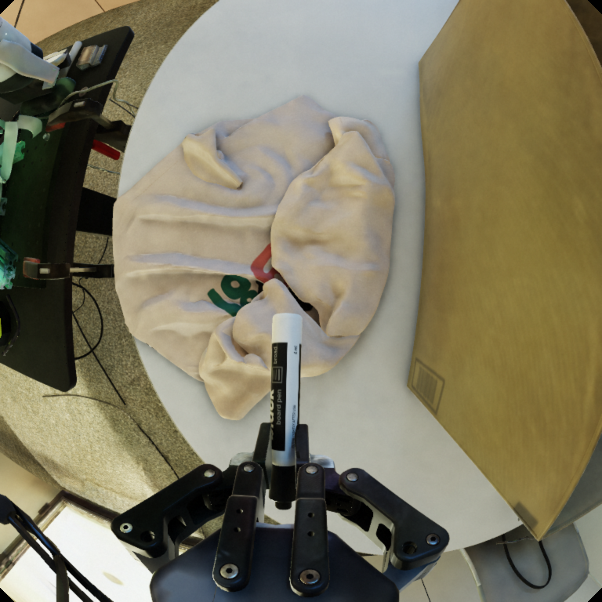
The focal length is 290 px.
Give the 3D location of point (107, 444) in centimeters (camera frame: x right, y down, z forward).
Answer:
(-101.2, 75.3, 112.8)

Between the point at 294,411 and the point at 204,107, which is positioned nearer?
the point at 294,411

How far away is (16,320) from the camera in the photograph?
0.989 ft

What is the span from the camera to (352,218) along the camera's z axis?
0.946 feet

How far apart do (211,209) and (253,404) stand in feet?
0.756

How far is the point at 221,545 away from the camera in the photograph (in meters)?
0.069

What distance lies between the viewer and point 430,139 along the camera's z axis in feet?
0.927

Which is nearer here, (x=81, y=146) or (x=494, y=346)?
(x=494, y=346)

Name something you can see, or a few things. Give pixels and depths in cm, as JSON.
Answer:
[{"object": "pink cloth", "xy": [184, 240], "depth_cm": 31.4}, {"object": "small metal block", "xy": [95, 57], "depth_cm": 25.4}]

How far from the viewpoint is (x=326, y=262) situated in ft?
0.971

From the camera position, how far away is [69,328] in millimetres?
320

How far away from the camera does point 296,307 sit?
285 mm

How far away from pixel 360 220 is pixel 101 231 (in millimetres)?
486

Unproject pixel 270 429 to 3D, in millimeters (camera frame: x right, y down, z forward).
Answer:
(-17, 73, 150)

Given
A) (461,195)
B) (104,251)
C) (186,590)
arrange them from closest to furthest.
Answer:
(186,590)
(461,195)
(104,251)

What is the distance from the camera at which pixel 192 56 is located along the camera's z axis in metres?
0.285

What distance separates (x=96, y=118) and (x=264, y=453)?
0.452 meters

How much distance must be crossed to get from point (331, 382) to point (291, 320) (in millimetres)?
196
